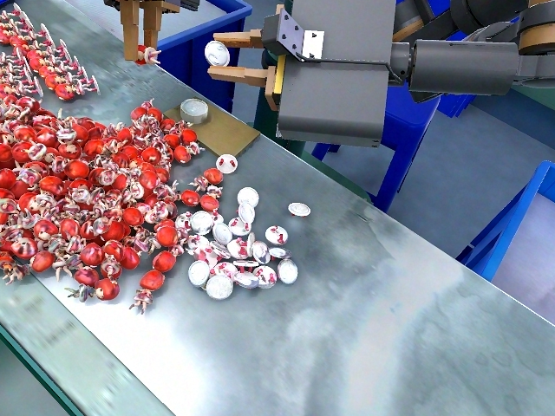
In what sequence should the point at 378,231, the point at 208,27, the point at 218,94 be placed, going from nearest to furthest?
the point at 378,231 → the point at 208,27 → the point at 218,94

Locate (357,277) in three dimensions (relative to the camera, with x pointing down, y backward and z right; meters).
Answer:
(0.075, -0.435, 0.086)

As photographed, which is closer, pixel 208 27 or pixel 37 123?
pixel 37 123

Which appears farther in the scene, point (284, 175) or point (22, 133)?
point (284, 175)

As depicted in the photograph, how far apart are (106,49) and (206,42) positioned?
52.7 cm

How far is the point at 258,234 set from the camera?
0.447m

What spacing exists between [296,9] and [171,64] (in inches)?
30.03

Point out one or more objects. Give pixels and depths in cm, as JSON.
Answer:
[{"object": "blue crate", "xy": [545, 178], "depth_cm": 92.4}, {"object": "short white cylinder", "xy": [197, 111], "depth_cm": 52.9}]

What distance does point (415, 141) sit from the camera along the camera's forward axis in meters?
1.173

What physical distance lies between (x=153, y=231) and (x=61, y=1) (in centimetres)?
49.5

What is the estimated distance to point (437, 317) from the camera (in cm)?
42.2

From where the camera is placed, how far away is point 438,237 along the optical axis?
1514 millimetres

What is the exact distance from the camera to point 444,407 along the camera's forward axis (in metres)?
0.365

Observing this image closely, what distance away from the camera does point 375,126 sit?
327 millimetres

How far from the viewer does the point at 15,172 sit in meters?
0.397

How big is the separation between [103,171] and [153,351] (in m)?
0.182

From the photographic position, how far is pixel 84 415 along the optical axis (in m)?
0.311

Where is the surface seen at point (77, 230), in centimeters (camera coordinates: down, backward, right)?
(2.0, -37.6, -18.5)
